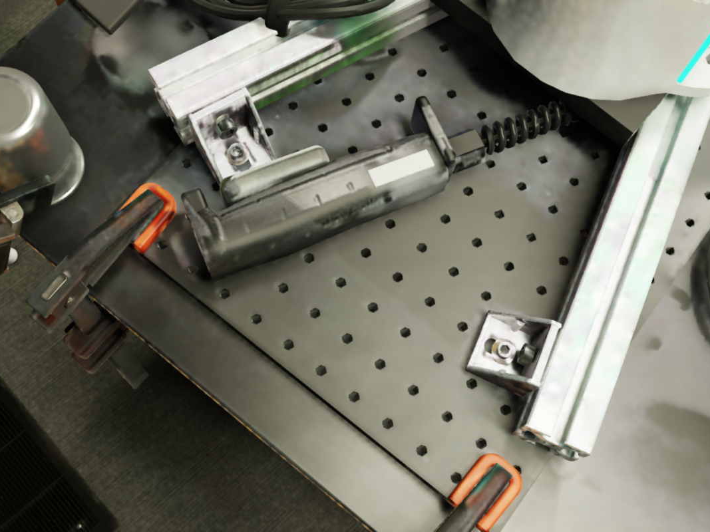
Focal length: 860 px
(1) Need the closer of point (326, 82) and point (223, 451) to the camera.
Solution: Point (326, 82).
(2) Quick one: depth of point (186, 386)? Use centimetres.
Solution: 143.9 cm.
(3) Is point (432, 195) more distant from the camera than 100 cm? (yes/no)
Solution: No.
(4) camera to point (24, 39) distance pls
Use centimetres.
Solution: 59.6 cm.
(5) How far does point (432, 195) sit from point (24, 39)? Use centimetres.
Solution: 30.1 cm.
